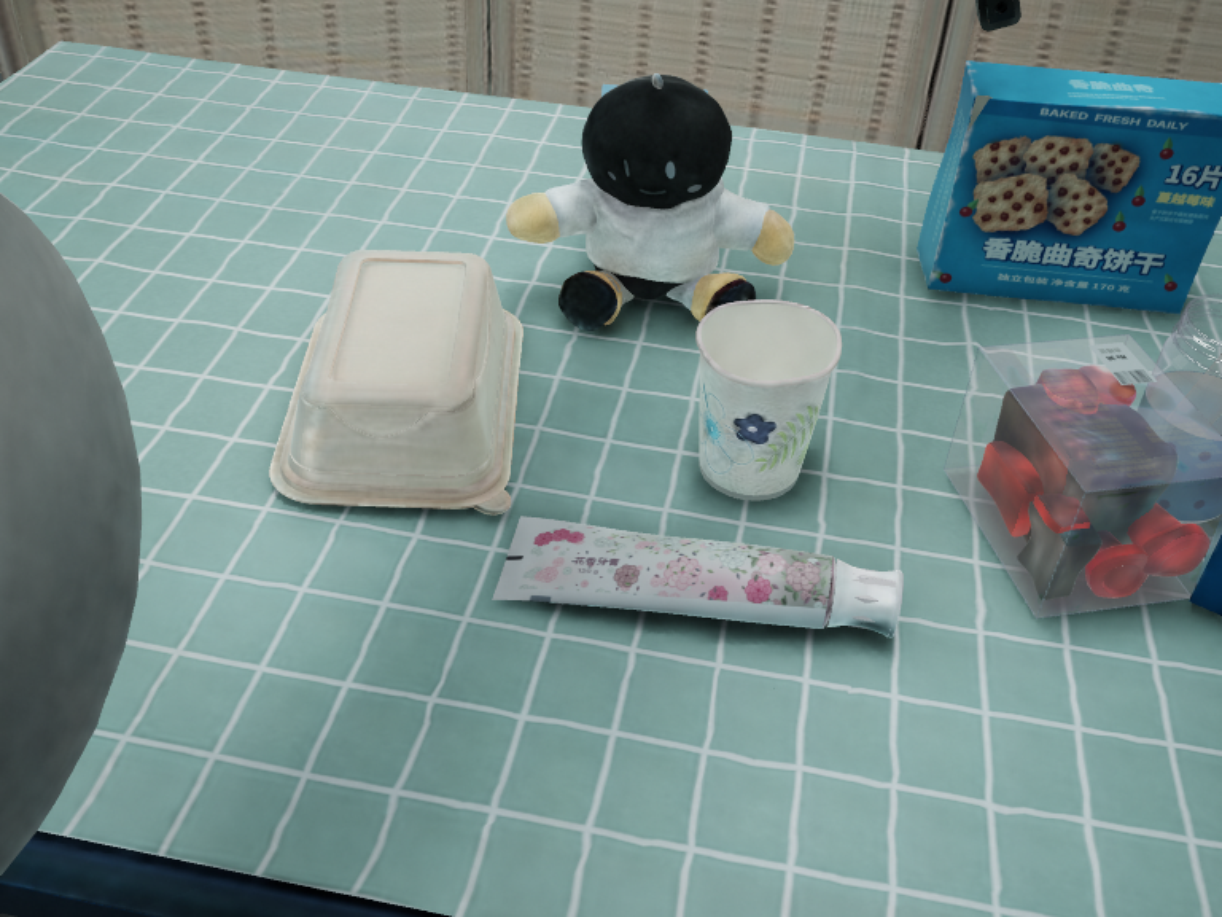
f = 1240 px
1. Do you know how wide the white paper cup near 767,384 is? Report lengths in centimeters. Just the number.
6.1
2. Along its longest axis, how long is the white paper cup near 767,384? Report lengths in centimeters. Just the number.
10.3
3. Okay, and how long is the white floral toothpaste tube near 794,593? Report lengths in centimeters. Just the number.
15.6
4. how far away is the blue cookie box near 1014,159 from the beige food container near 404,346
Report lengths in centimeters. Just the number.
38.3
